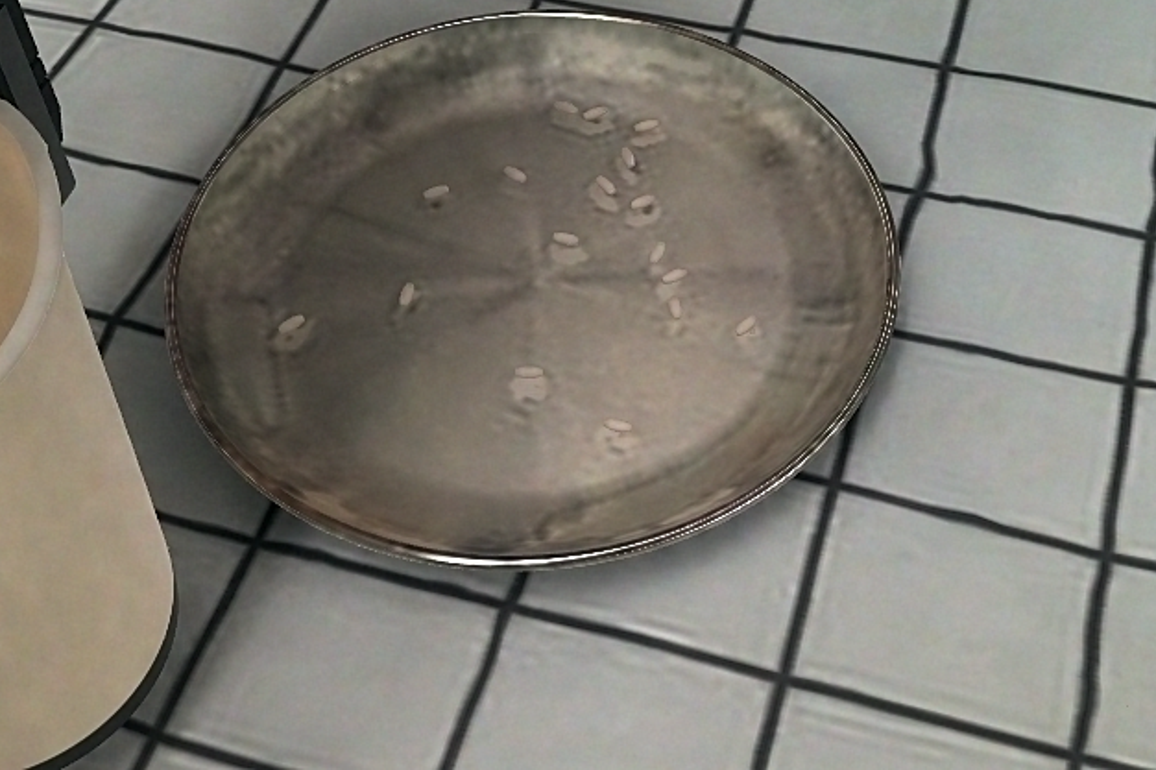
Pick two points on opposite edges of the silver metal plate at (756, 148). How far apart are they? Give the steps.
Actual size ≈ 13.8 cm
Edges: (164, 289), (901, 289)
Apparent size = 901 - 164 = 737 px
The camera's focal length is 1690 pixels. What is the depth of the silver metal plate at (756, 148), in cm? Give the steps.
Depth = focal length × actual size / apparent size = 1690 × 13.8 / 737 = 31.6 cm
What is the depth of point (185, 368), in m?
0.303
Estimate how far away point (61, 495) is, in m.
0.219
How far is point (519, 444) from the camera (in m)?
0.304
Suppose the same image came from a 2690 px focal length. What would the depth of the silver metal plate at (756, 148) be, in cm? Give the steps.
Depth = focal length × actual size / apparent size = 2690 × 13.8 / 737 = 50.4 cm
